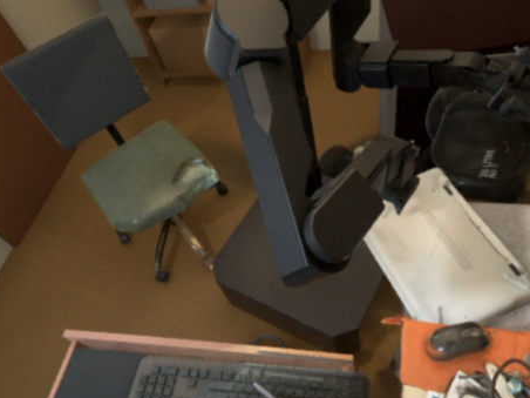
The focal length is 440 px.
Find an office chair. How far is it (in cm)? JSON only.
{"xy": [68, 95], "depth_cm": 159.3}
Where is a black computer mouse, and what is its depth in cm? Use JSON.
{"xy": [450, 337], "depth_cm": 69.7}
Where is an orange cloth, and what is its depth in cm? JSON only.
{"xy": [434, 375], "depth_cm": 69.6}
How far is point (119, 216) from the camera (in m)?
1.618
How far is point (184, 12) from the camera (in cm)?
230.3
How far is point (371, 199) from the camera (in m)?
0.664
